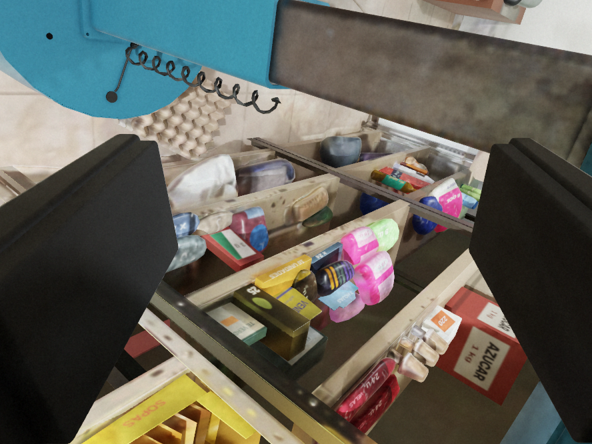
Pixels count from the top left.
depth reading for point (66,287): 4.7 cm
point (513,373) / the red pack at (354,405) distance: 56.8 cm
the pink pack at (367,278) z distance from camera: 109.4 cm
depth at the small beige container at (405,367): 72.5 cm
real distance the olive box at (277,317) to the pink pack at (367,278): 38.4 cm
